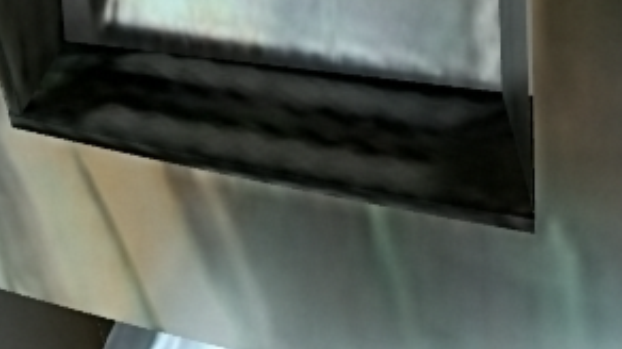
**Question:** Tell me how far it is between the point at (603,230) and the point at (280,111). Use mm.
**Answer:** Roughly 155 mm.

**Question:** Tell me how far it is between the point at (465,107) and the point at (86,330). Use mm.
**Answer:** Roughly 402 mm.

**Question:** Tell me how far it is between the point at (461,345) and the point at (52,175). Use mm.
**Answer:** Roughly 201 mm.

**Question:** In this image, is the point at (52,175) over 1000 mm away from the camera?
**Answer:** No.

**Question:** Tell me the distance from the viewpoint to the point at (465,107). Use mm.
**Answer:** 709 mm from the camera.

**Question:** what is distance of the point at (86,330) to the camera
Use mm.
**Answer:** I'd say 1030 mm.

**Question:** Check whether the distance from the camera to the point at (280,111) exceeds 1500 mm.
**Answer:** No.

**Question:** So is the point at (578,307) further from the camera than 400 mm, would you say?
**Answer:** Yes.

